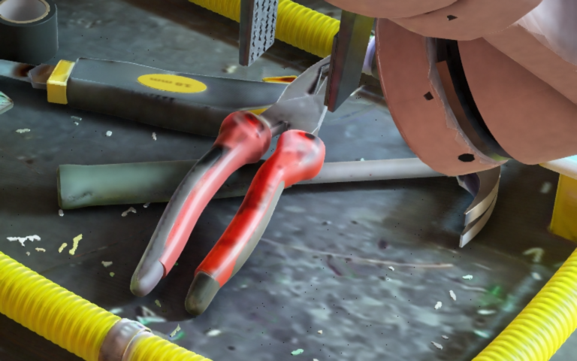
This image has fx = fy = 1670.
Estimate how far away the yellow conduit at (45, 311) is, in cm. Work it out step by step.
True span ≈ 2.4 cm
Edge pixels: (35, 331), (60, 286)
Apparent span = √((60 − 35)² + (331 − 286)²) = 51 px
Depth = focal length × true span / apparent span = 1670 × 2.4 / 51 = 78.6 cm
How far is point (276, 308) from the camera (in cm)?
82.4
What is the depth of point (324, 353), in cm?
79.9
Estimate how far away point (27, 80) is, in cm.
95.6
